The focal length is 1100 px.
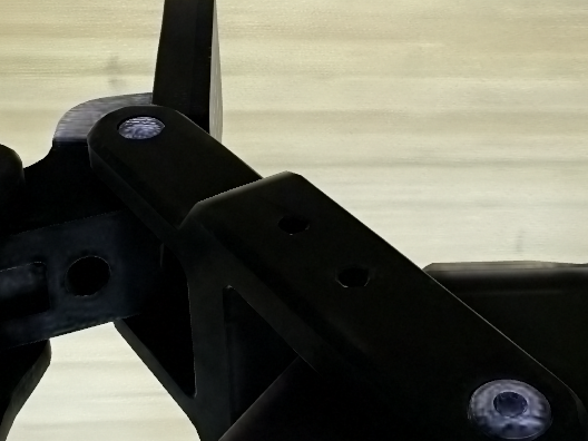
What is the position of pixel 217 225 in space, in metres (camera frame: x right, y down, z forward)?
(-0.007, 0.000, 0.097)

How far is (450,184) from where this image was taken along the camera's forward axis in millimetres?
560

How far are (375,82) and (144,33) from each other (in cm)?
11.0

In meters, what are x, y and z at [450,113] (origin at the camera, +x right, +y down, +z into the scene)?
(0.076, -0.052, 0.533)

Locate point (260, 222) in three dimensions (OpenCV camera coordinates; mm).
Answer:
(-3, 0, 97)

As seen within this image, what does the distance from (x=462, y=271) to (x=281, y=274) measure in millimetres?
20

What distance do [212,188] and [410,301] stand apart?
29 millimetres

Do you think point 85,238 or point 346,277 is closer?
point 346,277

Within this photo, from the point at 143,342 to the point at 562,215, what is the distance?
0.482m

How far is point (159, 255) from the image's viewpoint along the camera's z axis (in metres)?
0.123

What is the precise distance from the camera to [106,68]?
1.640 ft

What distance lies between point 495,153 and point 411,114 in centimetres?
5.1

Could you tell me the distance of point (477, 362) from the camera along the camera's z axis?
0.269 ft

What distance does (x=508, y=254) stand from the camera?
593 millimetres

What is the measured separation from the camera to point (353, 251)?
93 millimetres

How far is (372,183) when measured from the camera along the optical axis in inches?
21.83

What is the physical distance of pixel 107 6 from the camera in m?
0.481

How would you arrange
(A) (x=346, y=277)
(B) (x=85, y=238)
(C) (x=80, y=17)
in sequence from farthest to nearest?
1. (C) (x=80, y=17)
2. (B) (x=85, y=238)
3. (A) (x=346, y=277)

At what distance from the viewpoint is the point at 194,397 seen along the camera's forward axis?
11.6cm

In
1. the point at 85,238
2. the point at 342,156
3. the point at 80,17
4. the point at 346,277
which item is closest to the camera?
the point at 346,277

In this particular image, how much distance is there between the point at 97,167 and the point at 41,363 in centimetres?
2.5

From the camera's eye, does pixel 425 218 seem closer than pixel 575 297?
No
